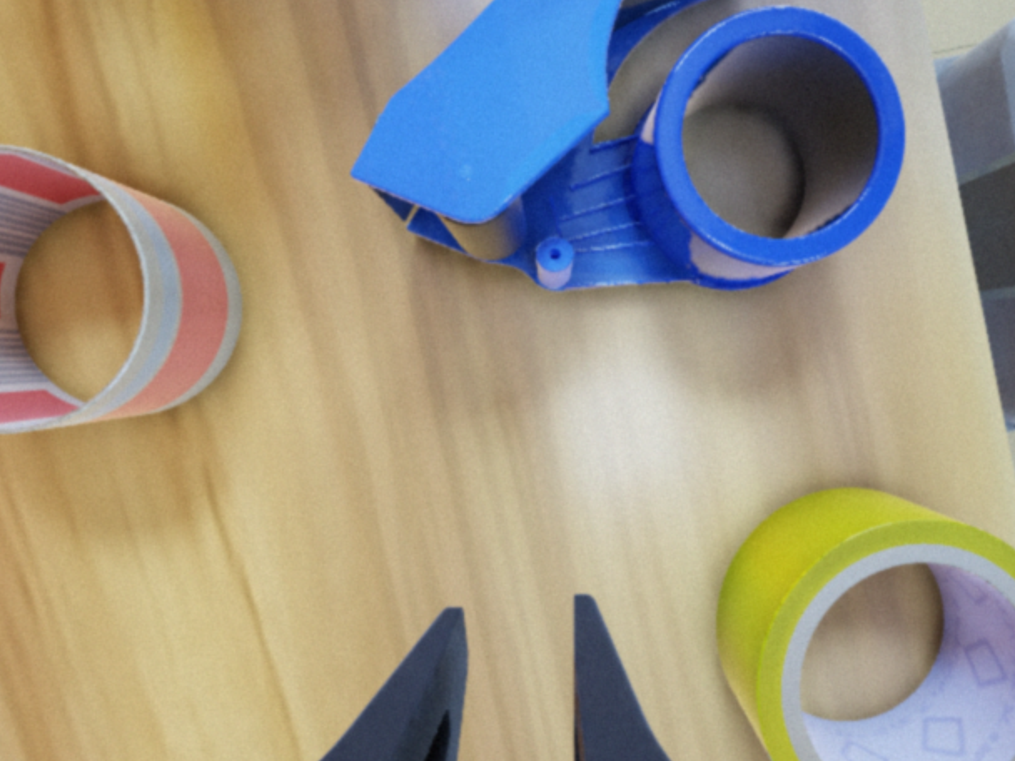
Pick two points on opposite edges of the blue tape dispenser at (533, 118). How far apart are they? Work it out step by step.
Physical span ≈ 14.3 cm
Edges: (352, 167), (856, 32)
Span in the image = √((856 - 352)² + (167 - 32)²) = 522 px
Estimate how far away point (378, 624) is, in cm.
20.4
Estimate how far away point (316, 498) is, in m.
0.202
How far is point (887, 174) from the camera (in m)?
0.159
